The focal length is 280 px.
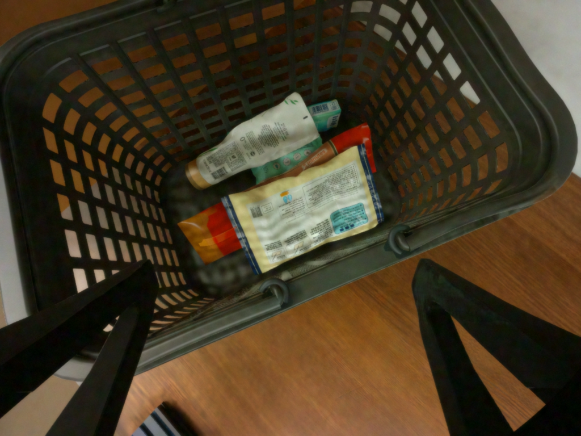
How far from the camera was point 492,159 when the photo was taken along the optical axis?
26.9 cm

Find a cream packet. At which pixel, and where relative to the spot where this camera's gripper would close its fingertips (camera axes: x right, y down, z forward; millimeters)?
[269,223], offset (-28, -12, 287)

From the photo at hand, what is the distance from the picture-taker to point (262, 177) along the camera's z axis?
1.447 ft

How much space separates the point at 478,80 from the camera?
0.261m

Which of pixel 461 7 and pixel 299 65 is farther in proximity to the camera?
pixel 299 65

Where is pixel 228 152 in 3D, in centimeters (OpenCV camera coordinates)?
(-9.1, -9.7, 42.1)

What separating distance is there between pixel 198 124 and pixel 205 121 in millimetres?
10

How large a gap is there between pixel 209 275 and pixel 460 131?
38.1cm

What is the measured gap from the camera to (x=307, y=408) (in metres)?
0.420

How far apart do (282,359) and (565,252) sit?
1.630 feet

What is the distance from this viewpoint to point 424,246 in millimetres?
204

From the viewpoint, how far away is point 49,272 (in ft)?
0.692

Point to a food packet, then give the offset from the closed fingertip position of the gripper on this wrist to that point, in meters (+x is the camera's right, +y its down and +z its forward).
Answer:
(198, 229), offset (-0.121, -0.005, 0.276)

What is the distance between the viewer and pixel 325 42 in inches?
14.21

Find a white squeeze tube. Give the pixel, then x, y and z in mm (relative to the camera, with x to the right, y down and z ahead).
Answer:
(283, 119), at (-10, -142, 408)

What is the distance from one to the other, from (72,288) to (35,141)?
134 mm

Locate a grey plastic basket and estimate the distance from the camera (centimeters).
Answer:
(38, 58), 25.1 centimeters

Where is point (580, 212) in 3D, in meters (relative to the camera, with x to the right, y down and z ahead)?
(0.499, -0.010, 0.488)

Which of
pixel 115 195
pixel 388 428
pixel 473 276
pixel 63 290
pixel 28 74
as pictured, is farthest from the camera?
pixel 473 276

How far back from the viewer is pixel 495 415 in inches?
3.10

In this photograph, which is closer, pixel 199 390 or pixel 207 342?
pixel 207 342
